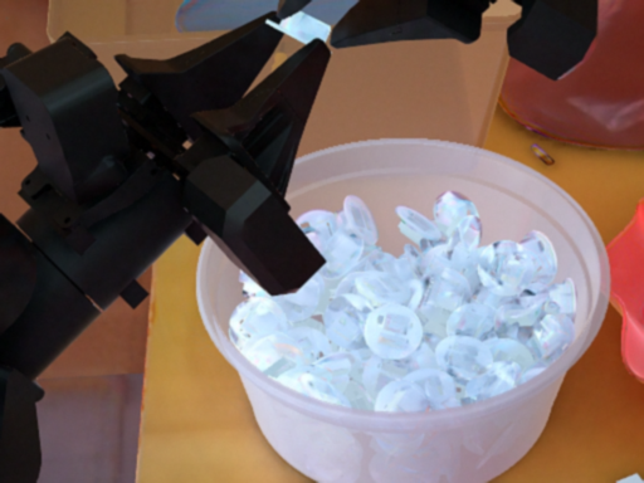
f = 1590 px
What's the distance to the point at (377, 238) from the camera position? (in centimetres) 99.0 cm
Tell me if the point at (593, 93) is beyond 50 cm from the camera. Yep
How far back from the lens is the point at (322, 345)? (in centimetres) 92.2 cm
